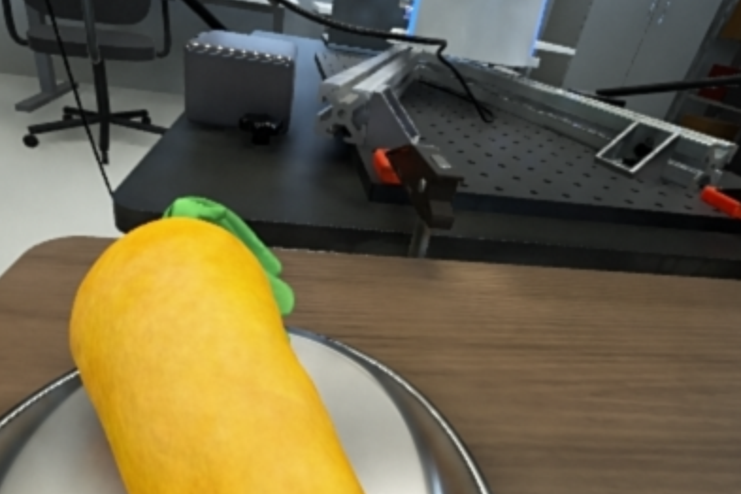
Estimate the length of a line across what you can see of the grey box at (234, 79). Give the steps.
Physical size ~ 8.2 cm
Edge pixels: (183, 74), (293, 86)
Apparent size = sqrt((293 - 183)**2 + (86 - 74)**2) = 111 px
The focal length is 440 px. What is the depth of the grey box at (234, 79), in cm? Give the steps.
Depth = focal length * physical size / apparent size = 440 * 8.2 / 111 = 32.5 cm
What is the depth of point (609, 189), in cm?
33.2
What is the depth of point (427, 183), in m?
0.210
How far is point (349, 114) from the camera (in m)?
0.319
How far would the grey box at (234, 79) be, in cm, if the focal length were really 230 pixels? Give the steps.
Depth = focal length * physical size / apparent size = 230 * 8.2 / 111 = 17.0 cm
